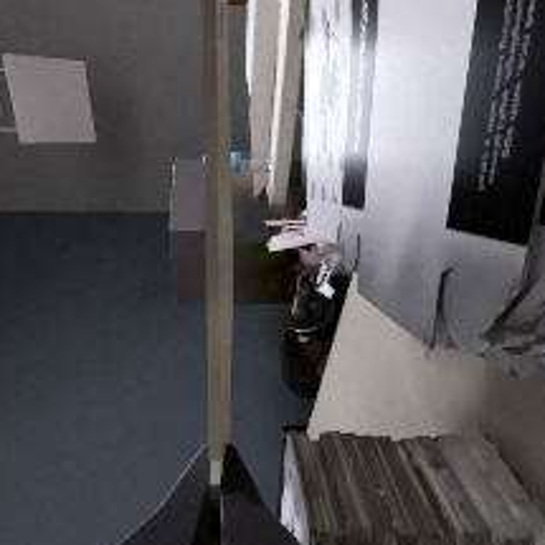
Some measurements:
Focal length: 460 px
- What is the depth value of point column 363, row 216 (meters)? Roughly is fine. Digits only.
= 0.29
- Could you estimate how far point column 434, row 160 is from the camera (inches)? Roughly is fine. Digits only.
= 8
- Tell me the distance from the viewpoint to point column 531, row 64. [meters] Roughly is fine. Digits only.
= 0.15
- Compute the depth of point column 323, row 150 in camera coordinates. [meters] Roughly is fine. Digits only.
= 0.39
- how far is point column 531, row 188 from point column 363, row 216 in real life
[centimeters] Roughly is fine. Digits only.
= 15
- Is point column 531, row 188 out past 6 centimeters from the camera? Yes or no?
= yes
